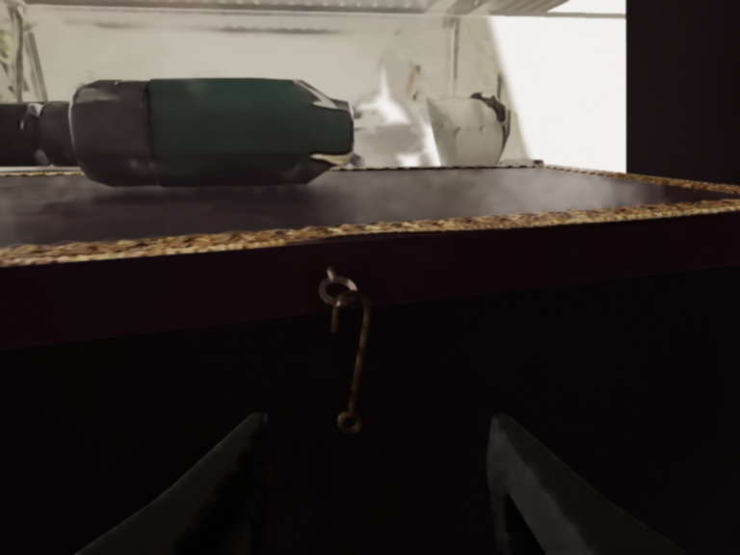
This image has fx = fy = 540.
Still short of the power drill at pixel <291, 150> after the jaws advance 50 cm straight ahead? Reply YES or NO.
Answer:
NO
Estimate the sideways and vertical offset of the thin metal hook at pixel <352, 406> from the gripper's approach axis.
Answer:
0.8 cm left, 4.1 cm down
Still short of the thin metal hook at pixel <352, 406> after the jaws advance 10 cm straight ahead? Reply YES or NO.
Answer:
NO
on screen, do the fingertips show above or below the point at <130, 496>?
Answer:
above
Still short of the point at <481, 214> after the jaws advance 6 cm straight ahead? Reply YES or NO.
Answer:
YES
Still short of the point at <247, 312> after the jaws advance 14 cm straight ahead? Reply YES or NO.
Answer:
NO
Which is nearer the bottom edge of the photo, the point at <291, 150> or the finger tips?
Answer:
the finger tips
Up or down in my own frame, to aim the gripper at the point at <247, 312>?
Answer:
down
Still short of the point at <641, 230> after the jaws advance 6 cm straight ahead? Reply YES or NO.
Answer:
YES
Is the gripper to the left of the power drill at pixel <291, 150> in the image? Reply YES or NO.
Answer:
NO
